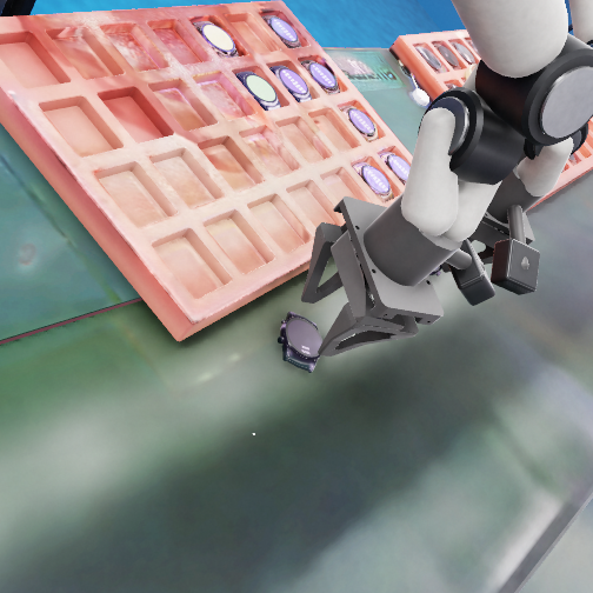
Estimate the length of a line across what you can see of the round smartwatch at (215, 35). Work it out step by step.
Physical span ≈ 5.0 cm
Endpoints: (203, 21), (234, 57)
Apparent span = √((234 − 203)² + (57 − 21)²) = 48 px
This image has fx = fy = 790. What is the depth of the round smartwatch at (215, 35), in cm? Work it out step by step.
Distance = focal length × physical span / apparent span = 790 × 5.0 / 48 = 82.3 cm
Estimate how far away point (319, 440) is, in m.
0.625
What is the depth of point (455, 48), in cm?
119.2
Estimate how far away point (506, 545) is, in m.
0.688
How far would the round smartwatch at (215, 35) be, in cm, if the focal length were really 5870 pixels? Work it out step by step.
Distance = focal length × physical span / apparent span = 5870 × 5.0 / 48 = 611.5 cm
